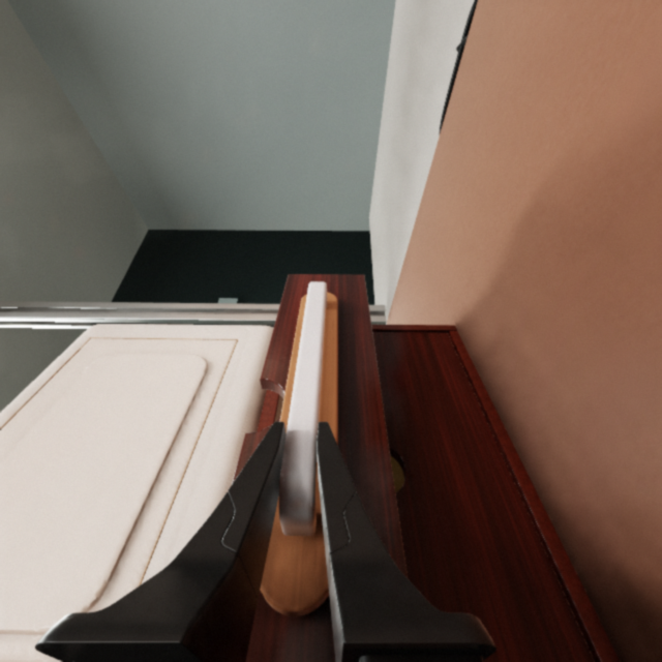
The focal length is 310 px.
how far away is the spot at pixel <395, 14> from the spot at pixel <221, 628>
Give it in centimetres. 124.3 cm
the depth at the spot at pixel <441, 429> (centimetres)? 25.7 cm
If I'm looking through this camera, how far away is the spot at pixel <49, 562> (centimetres)? 17.5 cm
which one is more distant the spot at pixel <452, 205> or the spot at pixel <221, 628> the spot at pixel <452, 205>
Depth of the spot at pixel <593, 93> from the viewer (centimetres)? 17.4 cm
What's the z-distance of the spot at pixel <566, 170> from the camera (centimetres)? 19.3 cm
How much is the distance from the spot at pixel <49, 562> to the spot at pixel <441, 429> (centimetres)? 27.1 cm
Straight-line distance, the spot at pixel <593, 93> to the spot at pixel <452, 205> (centimetres)? 21.0 cm
